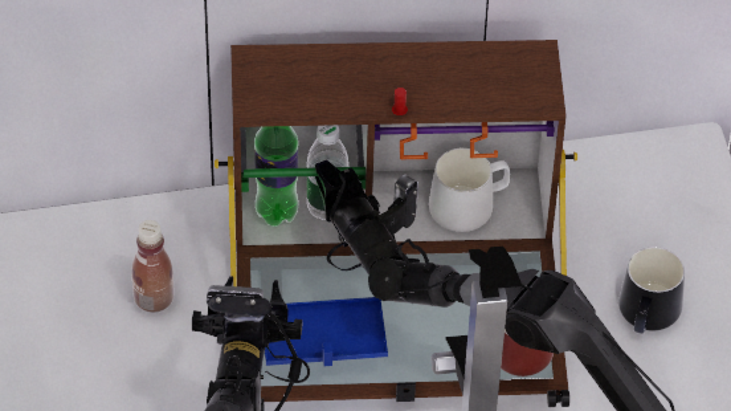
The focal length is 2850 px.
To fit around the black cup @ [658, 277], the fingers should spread 9 centimetres.
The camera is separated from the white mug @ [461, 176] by 420 centimetres.
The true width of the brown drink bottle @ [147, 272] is 6 centimetres.
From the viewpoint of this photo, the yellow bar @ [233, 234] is 402 centimetres away.
